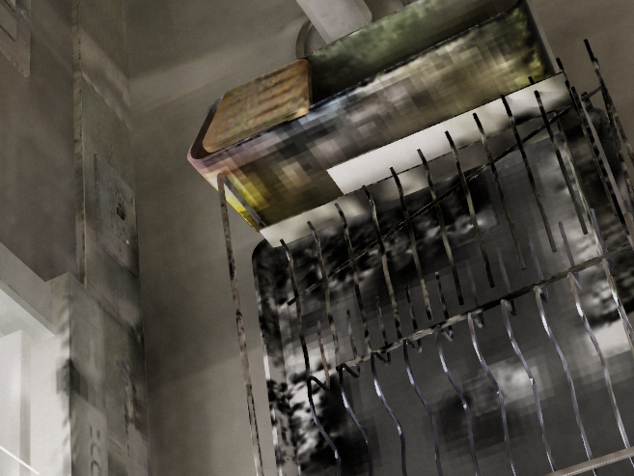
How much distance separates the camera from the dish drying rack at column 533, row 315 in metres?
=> Roughly 1.12 meters.
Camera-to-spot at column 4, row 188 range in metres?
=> Roughly 1.25 meters.
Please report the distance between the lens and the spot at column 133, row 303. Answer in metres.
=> Roughly 1.39 meters.
